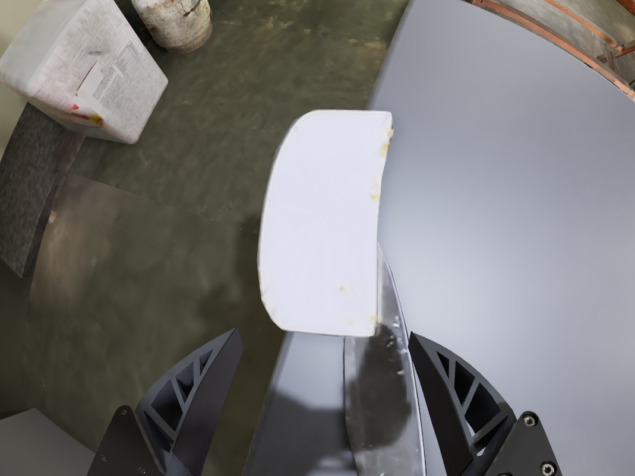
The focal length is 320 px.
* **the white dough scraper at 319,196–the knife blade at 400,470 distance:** 18cm
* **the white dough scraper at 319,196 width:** 7cm
